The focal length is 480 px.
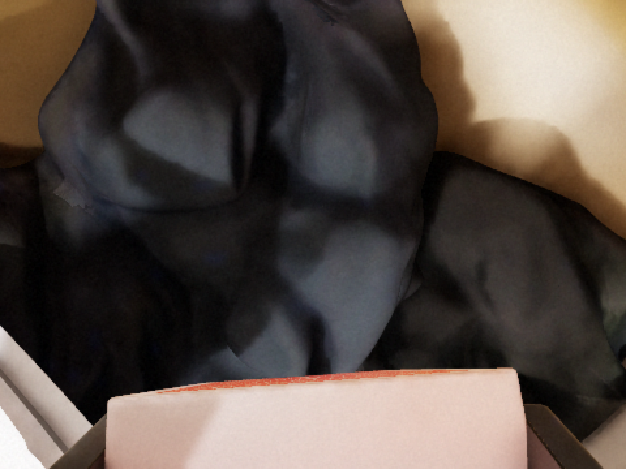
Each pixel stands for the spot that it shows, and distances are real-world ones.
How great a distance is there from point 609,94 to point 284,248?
0.300 m

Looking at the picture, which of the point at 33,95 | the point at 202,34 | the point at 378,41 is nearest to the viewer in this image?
the point at 378,41

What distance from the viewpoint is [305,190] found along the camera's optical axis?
1.116 feet

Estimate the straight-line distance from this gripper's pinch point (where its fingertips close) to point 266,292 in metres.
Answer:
0.227

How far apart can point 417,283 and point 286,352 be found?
5.09 inches

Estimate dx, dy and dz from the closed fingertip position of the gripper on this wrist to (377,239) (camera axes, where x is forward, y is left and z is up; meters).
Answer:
(0.208, -0.037, 0.038)

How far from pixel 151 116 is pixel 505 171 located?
301 mm

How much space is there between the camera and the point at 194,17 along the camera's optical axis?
380 mm

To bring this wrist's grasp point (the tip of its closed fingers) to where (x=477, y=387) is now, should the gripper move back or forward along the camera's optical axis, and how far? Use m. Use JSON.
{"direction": "back", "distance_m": 0.018}

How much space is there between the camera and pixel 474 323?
0.391m

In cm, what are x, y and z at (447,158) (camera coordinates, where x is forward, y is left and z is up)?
(39.6, -11.3, 6.4)

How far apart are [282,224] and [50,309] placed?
0.164 metres

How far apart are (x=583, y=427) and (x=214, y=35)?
422 millimetres

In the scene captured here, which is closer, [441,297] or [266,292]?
[266,292]

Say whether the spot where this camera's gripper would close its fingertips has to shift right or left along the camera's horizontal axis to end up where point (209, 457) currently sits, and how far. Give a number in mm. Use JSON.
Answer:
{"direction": "left", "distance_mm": 19}

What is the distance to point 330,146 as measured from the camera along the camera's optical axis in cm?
32.1

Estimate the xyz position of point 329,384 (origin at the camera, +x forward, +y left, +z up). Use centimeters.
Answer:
(7.7, -0.3, -2.4)

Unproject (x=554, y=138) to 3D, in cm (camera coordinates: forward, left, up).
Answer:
(40.6, -21.1, 8.4)

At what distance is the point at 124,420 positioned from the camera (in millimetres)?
74

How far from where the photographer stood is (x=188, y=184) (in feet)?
1.104

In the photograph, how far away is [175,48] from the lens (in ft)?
1.152

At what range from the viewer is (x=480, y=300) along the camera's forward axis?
0.380 meters

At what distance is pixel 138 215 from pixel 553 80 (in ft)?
1.162

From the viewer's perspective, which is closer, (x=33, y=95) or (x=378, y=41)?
(x=378, y=41)

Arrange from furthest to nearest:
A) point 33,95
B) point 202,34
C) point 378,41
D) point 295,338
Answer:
point 33,95, point 202,34, point 378,41, point 295,338

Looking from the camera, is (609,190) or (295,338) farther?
(609,190)

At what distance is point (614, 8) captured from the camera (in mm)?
372
